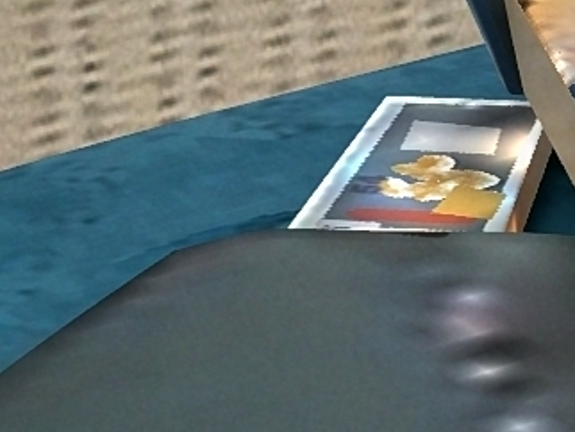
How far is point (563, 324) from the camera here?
604 millimetres

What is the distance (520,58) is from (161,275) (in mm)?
99

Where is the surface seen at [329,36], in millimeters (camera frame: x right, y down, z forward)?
(21, -88, 1716)

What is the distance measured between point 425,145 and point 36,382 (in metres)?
0.145

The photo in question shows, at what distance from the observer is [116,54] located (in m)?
1.671

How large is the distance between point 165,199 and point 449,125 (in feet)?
0.199

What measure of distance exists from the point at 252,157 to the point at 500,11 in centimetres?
7.4

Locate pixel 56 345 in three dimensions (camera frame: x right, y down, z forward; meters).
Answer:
(-0.040, 0.023, 0.609)

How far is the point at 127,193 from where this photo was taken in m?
0.726

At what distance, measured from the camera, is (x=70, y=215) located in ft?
2.353

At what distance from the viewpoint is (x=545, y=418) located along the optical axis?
0.570 m

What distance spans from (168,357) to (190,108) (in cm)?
109.9

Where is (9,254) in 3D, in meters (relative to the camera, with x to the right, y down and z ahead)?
(-0.056, 0.008, 0.700)

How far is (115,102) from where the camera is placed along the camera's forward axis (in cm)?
167.9

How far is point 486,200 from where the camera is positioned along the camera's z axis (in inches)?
26.96

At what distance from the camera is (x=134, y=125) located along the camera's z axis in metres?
1.687

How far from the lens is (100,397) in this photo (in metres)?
0.588
